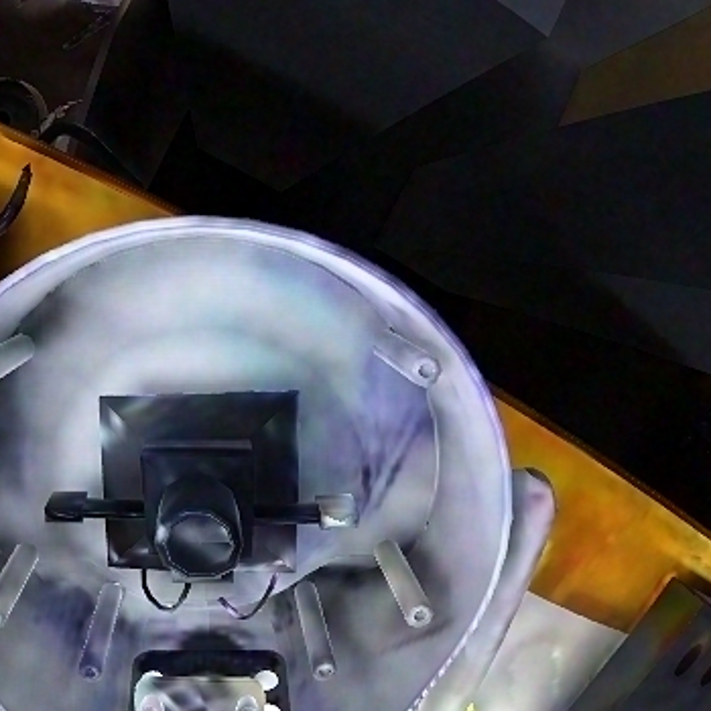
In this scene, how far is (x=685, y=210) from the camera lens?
1.058 ft

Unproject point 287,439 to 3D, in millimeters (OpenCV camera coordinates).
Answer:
(-14, 17, 127)

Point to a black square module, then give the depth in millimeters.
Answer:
(232, 488), 115 millimeters

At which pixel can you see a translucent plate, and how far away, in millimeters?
(167, 697), 112 millimeters

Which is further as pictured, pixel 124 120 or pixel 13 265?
pixel 124 120

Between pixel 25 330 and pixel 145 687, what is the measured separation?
84mm

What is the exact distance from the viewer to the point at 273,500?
0.13 metres

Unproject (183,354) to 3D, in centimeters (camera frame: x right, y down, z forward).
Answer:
(-3.7, 0.0, 13.1)

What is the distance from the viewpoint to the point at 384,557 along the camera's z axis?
149 millimetres

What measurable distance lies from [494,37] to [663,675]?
0.760 ft

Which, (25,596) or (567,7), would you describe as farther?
(567,7)

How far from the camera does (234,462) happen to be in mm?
114

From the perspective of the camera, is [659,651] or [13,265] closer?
[13,265]

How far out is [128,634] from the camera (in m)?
0.17

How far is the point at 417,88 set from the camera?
263 millimetres

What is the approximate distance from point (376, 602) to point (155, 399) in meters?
0.09

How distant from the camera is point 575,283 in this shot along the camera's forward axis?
444 millimetres

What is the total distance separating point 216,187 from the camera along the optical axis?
87.9cm

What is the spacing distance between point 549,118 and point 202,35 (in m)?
0.80
